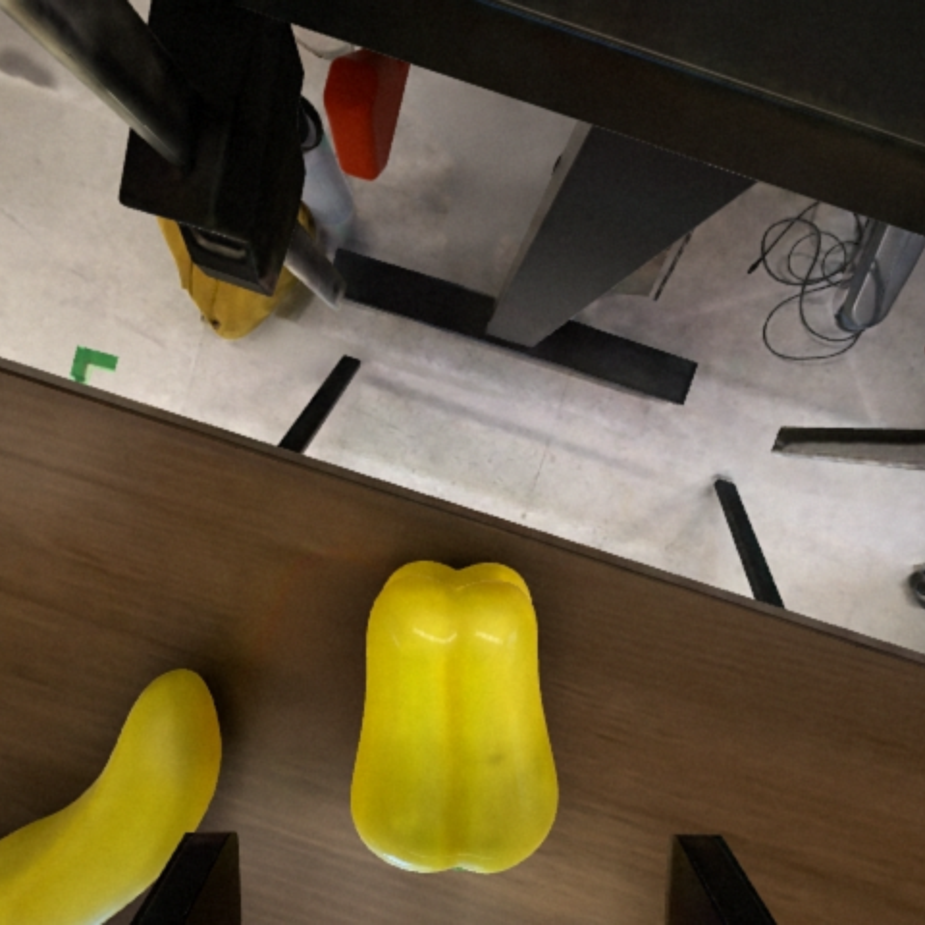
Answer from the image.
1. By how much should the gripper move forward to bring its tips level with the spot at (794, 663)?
0.05 m
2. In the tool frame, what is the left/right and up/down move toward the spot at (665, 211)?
Right: 0.11 m, then up: 0.17 m
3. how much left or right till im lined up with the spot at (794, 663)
Right: 0.10 m
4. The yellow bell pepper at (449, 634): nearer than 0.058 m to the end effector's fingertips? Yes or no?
Yes
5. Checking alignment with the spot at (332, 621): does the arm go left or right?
Left
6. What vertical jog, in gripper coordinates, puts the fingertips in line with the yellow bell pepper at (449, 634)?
Up: 0.03 m
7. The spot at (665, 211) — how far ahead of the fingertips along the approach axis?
0.18 m
